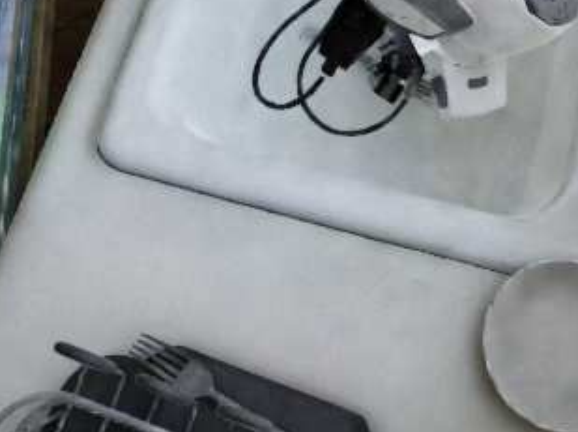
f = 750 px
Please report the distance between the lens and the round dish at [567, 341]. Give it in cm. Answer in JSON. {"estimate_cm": 62.5}
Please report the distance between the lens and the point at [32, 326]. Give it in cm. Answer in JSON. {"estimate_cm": 69.2}
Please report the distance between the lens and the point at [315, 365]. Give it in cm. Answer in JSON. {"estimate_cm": 65.5}
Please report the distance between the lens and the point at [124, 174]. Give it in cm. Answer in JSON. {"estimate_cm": 70.7}
